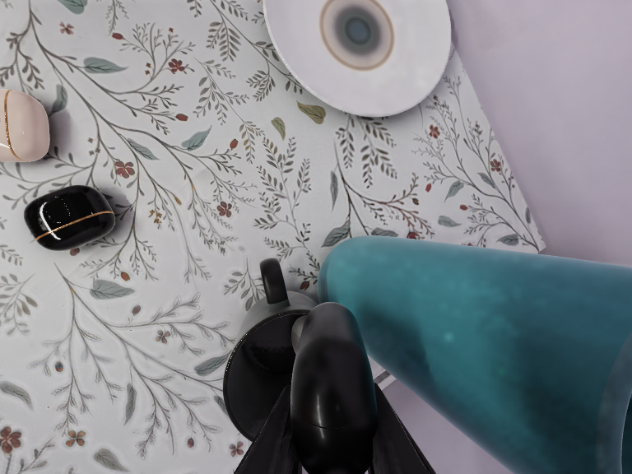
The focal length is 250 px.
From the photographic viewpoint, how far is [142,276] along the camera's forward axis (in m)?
0.22

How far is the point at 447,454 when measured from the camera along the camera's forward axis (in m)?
0.23

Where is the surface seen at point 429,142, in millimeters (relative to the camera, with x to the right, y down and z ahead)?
(131, -109, 289)

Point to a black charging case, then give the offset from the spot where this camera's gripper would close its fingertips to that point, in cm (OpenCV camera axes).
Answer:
(331, 383), offset (-0.2, -2.0, -2.6)

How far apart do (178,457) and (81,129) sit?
0.30 m

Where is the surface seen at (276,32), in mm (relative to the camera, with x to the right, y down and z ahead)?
(-36, -187, 229)

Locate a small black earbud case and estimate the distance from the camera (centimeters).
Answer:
(81, 221), 19.4 centimeters

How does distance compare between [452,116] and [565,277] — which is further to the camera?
[452,116]

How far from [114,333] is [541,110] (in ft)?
1.54

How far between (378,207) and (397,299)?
167mm

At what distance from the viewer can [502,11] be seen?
0.25 meters

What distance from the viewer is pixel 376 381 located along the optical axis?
0.33 meters

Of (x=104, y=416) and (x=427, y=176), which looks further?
(x=427, y=176)

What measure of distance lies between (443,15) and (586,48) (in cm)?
13.2

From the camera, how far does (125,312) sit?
0.723 ft

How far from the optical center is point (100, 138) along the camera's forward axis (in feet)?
0.72

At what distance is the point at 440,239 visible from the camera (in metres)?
0.29

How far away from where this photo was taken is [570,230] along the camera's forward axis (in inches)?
11.68

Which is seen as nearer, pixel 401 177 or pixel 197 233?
pixel 197 233
